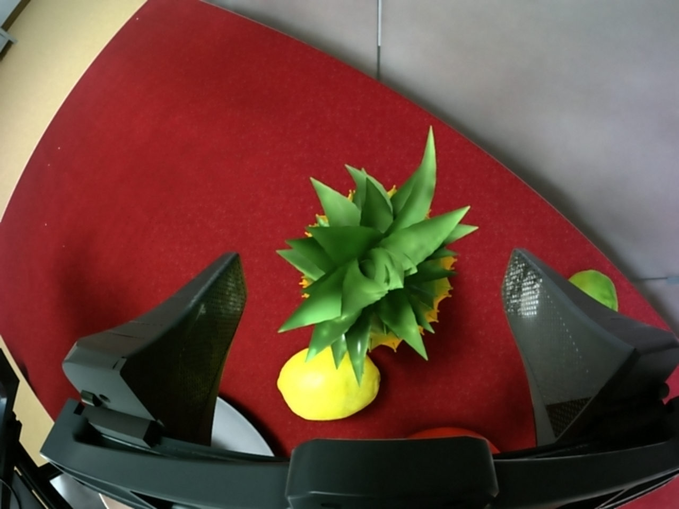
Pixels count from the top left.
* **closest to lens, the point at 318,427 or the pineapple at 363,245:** The pineapple at 363,245
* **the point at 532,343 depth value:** 10 centimetres
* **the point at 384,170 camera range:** 31 centimetres
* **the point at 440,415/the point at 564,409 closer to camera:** The point at 564,409
